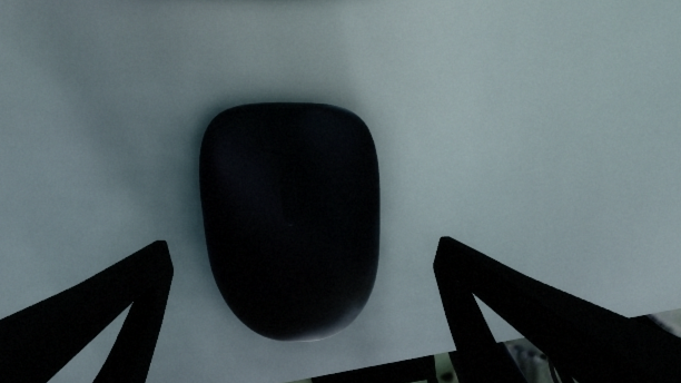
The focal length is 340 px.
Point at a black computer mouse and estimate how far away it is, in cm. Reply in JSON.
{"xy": [286, 174], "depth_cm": 10.7}
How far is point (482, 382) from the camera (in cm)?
9.0
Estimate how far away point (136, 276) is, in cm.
9.0
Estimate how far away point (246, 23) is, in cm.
11.4
